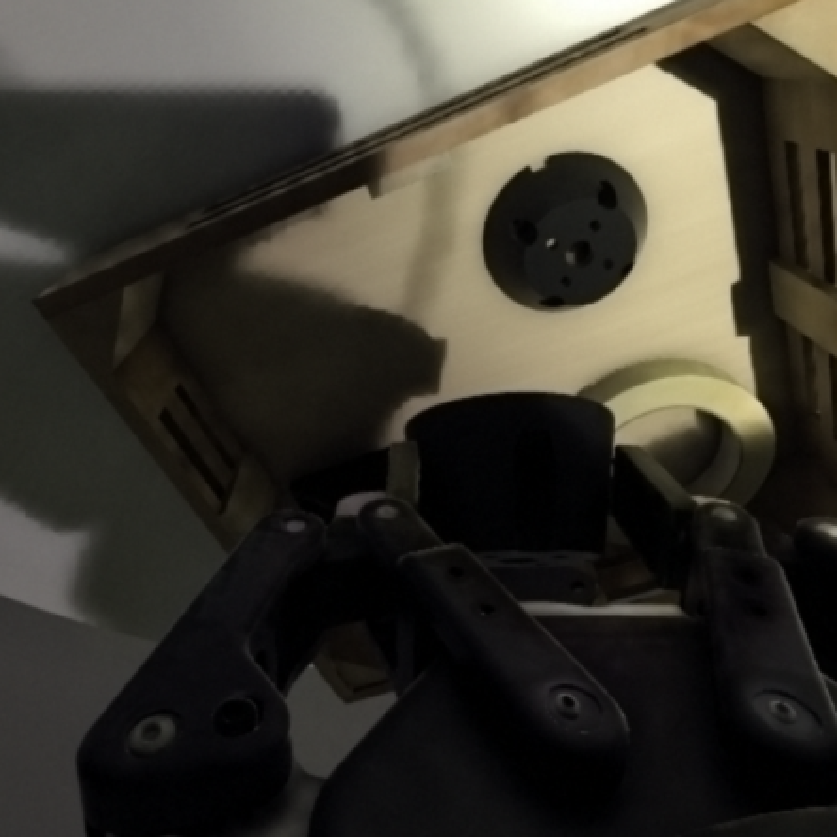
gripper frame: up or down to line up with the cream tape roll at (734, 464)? Down
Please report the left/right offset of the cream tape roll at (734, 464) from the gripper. Right: 14.3 centimeters
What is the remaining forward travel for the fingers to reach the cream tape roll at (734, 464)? 12.4 centimeters
